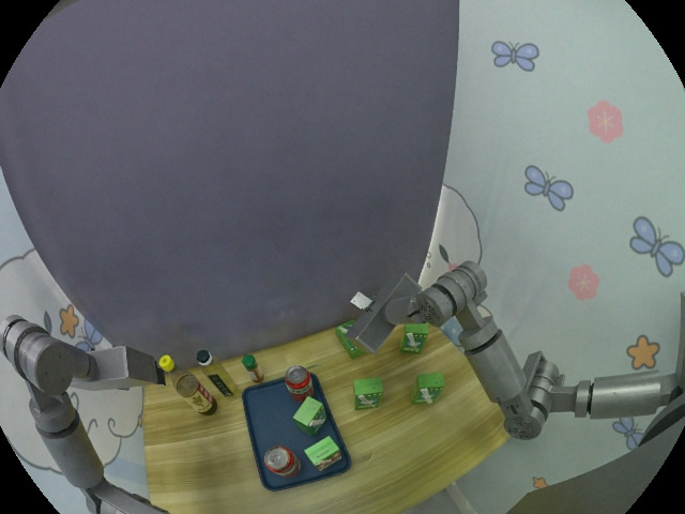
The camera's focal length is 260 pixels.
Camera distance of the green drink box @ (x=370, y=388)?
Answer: 546 mm
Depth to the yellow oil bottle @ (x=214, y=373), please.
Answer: 521 mm
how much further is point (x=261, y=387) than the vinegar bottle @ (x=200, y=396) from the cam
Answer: 130 mm
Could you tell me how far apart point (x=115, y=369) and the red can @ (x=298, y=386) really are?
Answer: 401 mm
